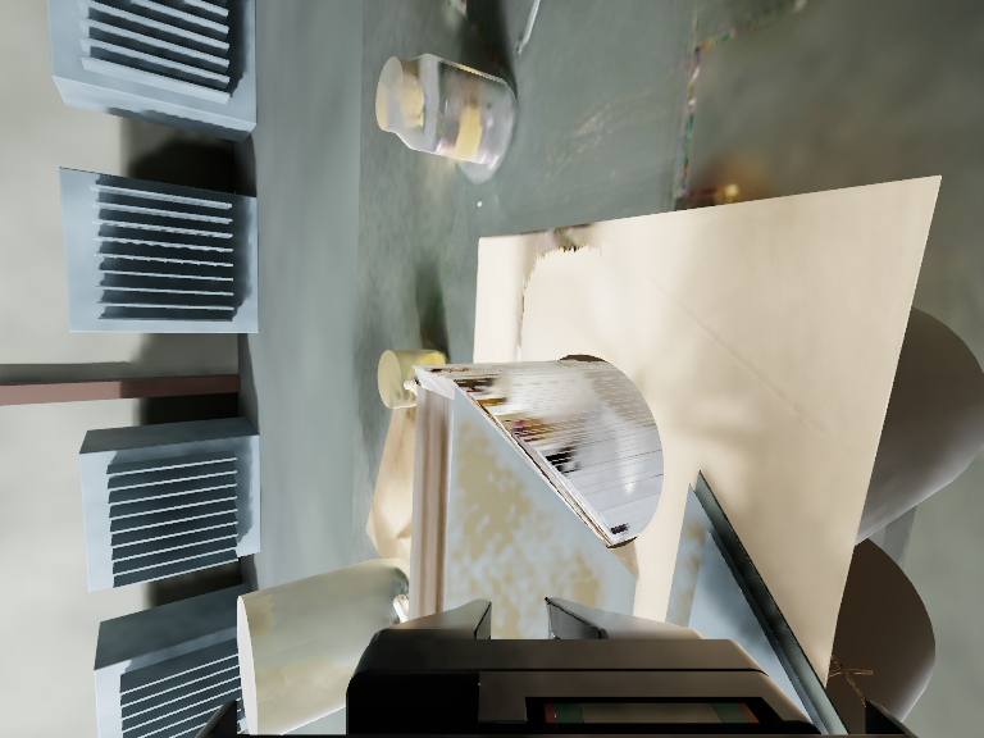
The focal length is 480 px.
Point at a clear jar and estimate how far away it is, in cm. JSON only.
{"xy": [467, 127], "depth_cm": 102.2}
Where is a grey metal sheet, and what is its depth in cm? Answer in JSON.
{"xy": [678, 591], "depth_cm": 21.4}
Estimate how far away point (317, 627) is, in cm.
132.2
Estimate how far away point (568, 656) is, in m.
0.079
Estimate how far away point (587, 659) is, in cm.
7.9
